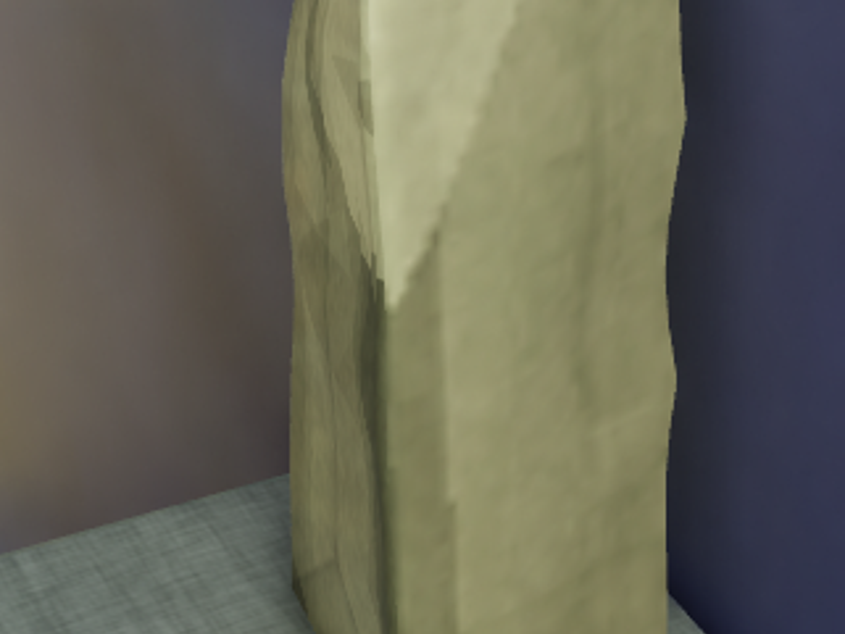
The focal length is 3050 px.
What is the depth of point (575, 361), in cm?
109.5
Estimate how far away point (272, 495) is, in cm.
128.3
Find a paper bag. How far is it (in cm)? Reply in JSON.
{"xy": [504, 132], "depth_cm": 101.7}
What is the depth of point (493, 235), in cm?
103.6
